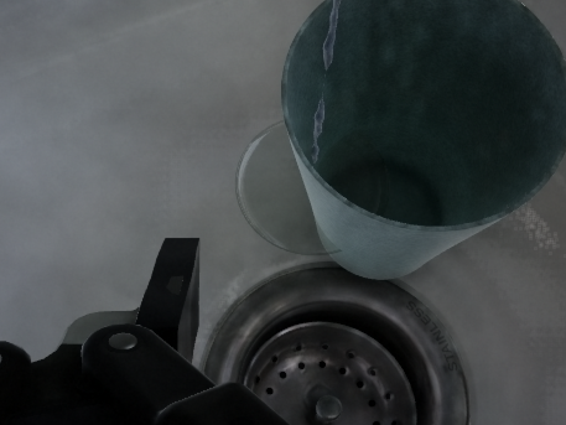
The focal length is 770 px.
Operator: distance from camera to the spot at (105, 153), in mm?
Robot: 359
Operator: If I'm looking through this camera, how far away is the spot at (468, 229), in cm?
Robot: 22.2
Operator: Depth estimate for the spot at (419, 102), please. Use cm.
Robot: 31.1
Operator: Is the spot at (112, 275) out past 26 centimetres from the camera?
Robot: yes
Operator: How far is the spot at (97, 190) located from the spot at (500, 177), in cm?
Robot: 17.8
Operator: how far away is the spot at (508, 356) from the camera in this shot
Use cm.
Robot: 33.3
